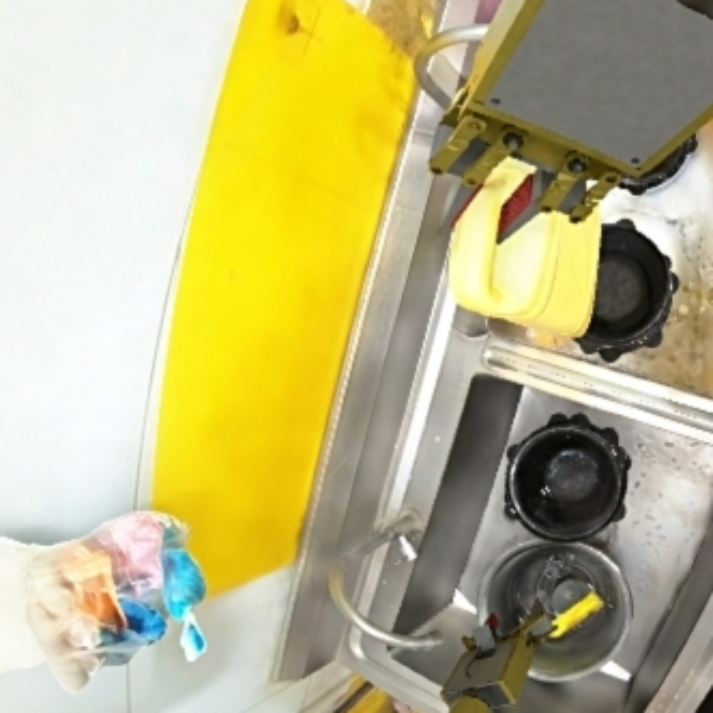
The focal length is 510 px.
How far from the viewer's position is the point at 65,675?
0.34m

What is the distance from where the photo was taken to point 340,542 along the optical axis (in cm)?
71.1

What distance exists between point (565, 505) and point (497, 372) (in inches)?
12.39

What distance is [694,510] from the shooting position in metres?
0.70

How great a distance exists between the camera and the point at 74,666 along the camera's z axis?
1.095 feet

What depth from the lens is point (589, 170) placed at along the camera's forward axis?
8.87 inches

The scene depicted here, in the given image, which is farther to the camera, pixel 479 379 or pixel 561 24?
pixel 479 379

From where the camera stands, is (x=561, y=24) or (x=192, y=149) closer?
(x=561, y=24)

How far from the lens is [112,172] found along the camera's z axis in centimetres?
35.3

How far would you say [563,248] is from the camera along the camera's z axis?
36.4 centimetres

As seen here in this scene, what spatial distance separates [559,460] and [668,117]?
73.8cm

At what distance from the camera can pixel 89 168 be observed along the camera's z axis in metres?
0.34

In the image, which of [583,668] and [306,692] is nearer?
[583,668]

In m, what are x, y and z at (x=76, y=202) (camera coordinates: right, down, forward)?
(-0.214, -0.114, 0.338)

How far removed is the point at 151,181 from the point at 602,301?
0.68m

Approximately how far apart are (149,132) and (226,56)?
10.2 cm

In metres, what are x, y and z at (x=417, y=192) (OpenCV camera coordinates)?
(0.077, -0.212, 0.633)
